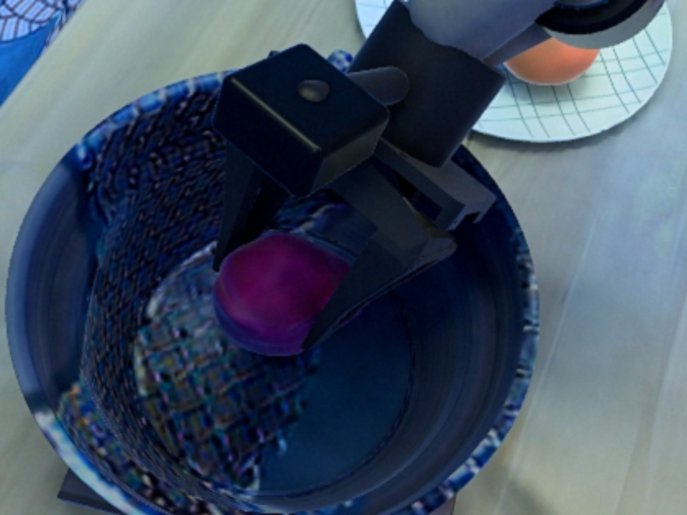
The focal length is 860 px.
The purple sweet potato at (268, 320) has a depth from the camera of 35.9cm.
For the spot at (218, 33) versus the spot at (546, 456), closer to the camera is the spot at (546, 456).
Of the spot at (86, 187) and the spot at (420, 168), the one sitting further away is the spot at (86, 187).
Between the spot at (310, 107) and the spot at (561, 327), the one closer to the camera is the spot at (310, 107).
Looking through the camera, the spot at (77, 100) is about 60.3cm away.
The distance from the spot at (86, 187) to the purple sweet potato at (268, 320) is 11.8cm.
